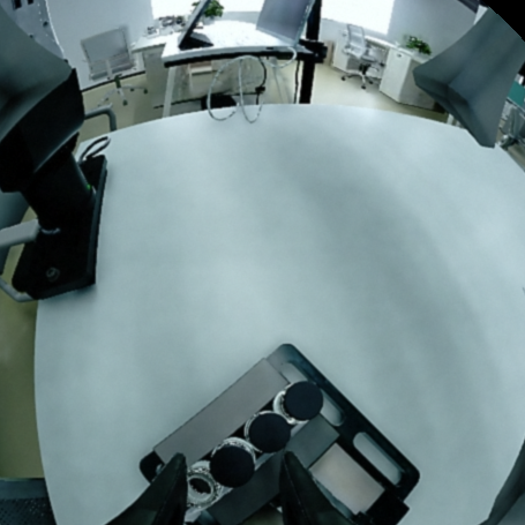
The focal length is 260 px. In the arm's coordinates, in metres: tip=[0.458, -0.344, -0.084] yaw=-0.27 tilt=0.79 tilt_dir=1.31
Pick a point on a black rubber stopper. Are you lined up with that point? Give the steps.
Black rubber stopper: at (298, 400)
Where the gripper would land, going straight down: (234, 460)
Error right in the image ≈ 0.029 m
Error up in the image ≈ 0.026 m
Image right, in the arm's axes = (cos(yaw), sin(yaw)) = (cos(-0.27), sin(-0.27)) = (0.964, -0.267)
Image up, in the arm's axes = (-sin(yaw), cos(yaw)) = (0.267, 0.964)
Move = error right × image right + error up × image up = 0.029 × (0.964, -0.267) + 0.026 × (0.267, 0.964) = (0.035, 0.017) m
New position = tip + move = (0.458, -0.344) + (0.035, 0.017) = (0.493, -0.327) m
Distance to move = √(0.035² + 0.017²) = 0.039 m
Lined up (within 0.02 m)? 0.039 ≥ 0.02, so no
